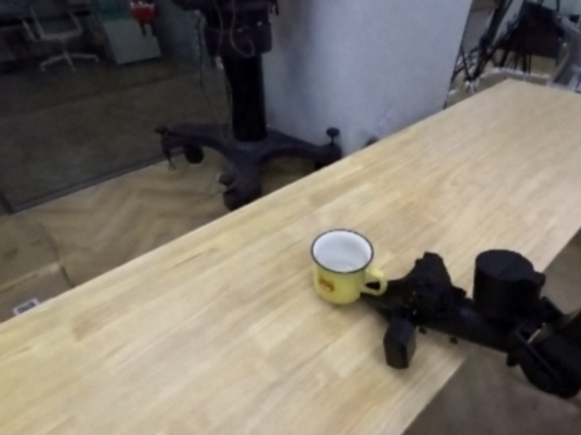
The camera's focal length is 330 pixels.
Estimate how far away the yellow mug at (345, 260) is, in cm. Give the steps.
Real size ≈ 11.7 cm
Edge pixels: (339, 229), (354, 300)
Size in the image = √((354 - 339)² + (300 - 229)²) = 73 px
Distance = focal length × real size / size in the image = 330 × 11.7 / 73 = 52.9 cm
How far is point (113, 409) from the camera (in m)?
0.427
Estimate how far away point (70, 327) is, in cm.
52.3
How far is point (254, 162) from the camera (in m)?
1.786
